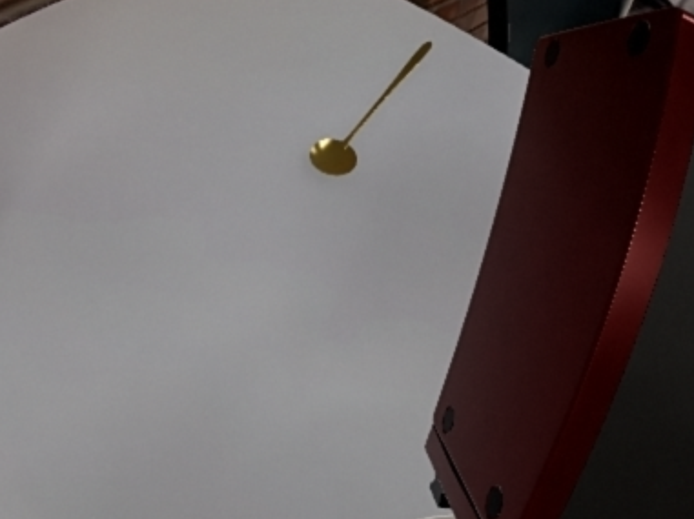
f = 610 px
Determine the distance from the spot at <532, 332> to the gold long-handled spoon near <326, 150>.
26.0 cm
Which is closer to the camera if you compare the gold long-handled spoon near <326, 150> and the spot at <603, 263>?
The spot at <603, 263>
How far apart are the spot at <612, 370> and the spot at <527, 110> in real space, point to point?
5.1 cm
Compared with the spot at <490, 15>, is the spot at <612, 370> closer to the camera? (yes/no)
Yes
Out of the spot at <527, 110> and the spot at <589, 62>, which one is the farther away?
The spot at <527, 110>
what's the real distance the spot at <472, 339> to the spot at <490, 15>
64.7 cm
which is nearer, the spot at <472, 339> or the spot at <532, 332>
The spot at <532, 332>
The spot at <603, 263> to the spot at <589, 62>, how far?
3.2 cm
